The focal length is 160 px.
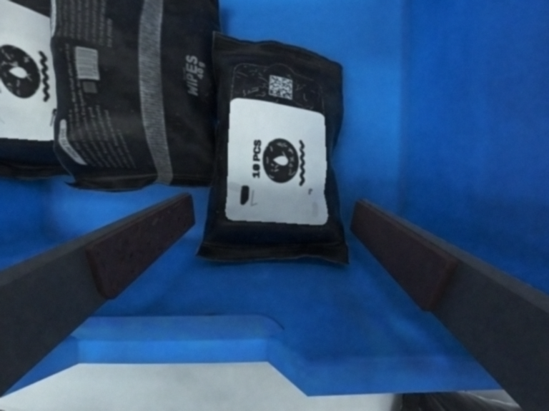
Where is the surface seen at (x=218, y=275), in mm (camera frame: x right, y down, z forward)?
(-30, 38, 87)

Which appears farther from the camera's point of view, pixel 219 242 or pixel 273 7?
pixel 273 7

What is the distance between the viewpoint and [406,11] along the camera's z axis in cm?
11.7

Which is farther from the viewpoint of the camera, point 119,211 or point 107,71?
point 119,211

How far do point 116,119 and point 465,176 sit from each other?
0.18 meters

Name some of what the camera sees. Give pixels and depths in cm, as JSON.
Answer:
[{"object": "black packet", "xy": [278, 155], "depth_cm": 8.6}]

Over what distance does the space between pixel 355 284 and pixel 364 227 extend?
28 millimetres

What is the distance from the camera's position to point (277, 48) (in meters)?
0.10

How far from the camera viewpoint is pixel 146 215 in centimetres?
6.4

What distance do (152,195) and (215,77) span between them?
94 millimetres

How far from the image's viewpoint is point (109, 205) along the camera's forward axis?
12.2 cm

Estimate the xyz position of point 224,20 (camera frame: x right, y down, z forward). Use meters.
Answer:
(-0.036, -0.136, 0.119)

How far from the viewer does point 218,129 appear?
0.322 ft

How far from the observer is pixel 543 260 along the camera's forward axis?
0.07 meters

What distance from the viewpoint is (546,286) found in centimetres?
6.3

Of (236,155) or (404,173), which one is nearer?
(236,155)

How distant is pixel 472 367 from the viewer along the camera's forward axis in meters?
0.05

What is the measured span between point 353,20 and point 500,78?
0.327ft
